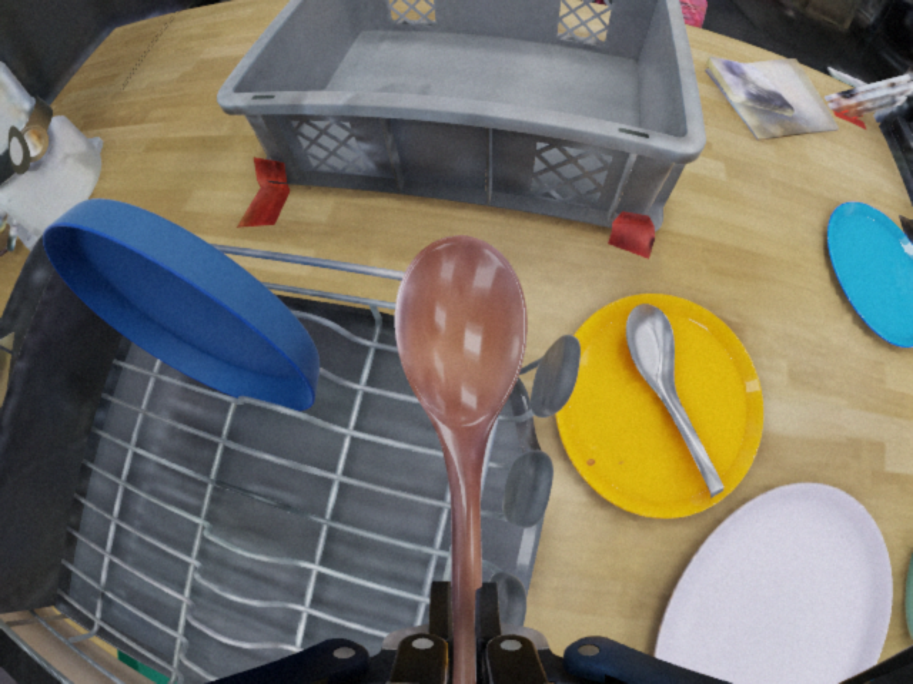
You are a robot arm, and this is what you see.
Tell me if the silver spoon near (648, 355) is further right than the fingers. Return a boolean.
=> True
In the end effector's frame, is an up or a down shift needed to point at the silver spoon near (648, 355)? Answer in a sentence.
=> To aim directly at the silver spoon near (648, 355), the end effector must shift, in its own frame, up.
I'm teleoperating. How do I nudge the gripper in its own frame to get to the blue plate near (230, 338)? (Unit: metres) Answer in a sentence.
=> In the end effector's frame, the offset from the fingertips to the blue plate near (230, 338) is 0.140 meters left, 0.100 meters up and 0.117 meters forward.
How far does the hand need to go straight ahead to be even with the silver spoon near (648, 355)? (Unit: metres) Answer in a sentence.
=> For the fingertips to be even with the silver spoon near (648, 355), the arm must advance 0.197 meters.
